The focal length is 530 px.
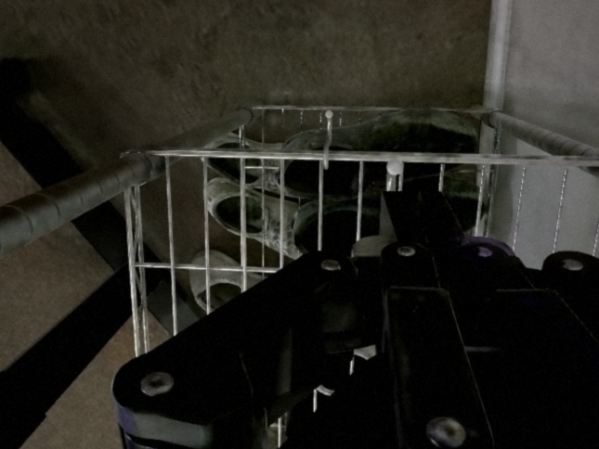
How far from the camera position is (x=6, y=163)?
1043mm

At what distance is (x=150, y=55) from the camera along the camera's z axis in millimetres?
957

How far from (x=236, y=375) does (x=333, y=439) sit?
0.019 m

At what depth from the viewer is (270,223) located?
0.928m

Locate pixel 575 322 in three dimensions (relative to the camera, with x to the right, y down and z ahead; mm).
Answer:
(49, 17, 93)

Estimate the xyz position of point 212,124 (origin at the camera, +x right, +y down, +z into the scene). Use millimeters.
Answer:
(-101, -116, 617)

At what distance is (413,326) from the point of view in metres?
0.092

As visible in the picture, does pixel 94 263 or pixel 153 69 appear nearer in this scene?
pixel 153 69

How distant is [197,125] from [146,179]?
59.2cm

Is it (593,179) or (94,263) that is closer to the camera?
(593,179)

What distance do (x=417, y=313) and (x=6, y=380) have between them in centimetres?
64.4

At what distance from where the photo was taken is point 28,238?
0.860 feet

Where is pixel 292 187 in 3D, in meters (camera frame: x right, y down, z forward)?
(-0.009, -0.053, 0.768)

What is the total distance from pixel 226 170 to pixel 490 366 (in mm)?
893

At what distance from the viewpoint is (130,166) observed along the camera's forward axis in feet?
1.254

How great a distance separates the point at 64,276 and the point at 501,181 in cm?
86.5

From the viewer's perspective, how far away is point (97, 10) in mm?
942

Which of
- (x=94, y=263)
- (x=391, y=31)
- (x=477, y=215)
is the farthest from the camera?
(x=94, y=263)

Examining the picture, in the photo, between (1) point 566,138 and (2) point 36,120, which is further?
(2) point 36,120

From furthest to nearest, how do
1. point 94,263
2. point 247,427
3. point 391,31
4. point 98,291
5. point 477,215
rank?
point 94,263 → point 391,31 → point 98,291 → point 477,215 → point 247,427

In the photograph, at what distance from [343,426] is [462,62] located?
927 millimetres

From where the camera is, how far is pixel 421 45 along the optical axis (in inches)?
35.81

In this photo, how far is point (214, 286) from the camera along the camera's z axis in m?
1.045
